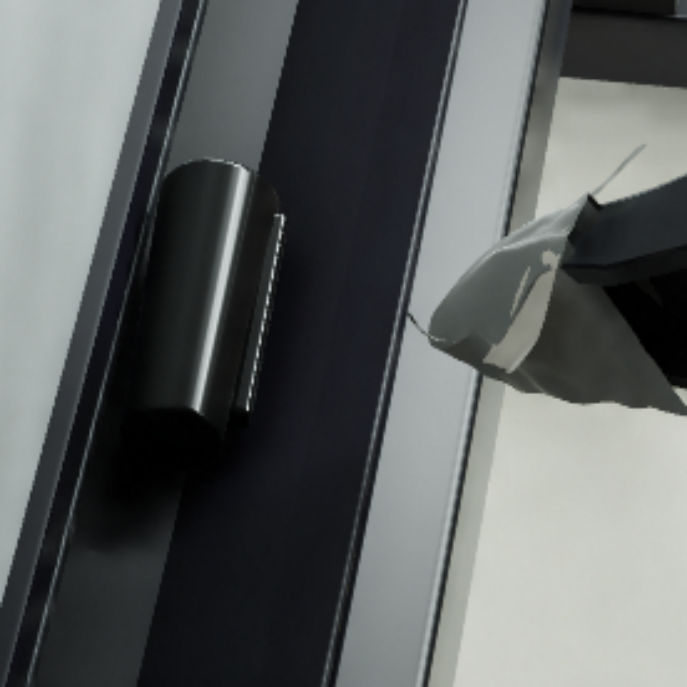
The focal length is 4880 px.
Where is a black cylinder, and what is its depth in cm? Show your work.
Position in the image: (212, 232)
Opposite edges: (142, 305), (268, 326)
Size in the image = √((268 - 142)² + (326 - 305)²) = 128 px
Real size ≈ 1.5 cm
Distance from the camera = focal length × real size / size in the image = 4880 × 1.5 / 128 = 57.2 cm
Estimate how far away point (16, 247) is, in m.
0.516
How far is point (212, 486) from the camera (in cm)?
55.7
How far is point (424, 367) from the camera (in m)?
1.012
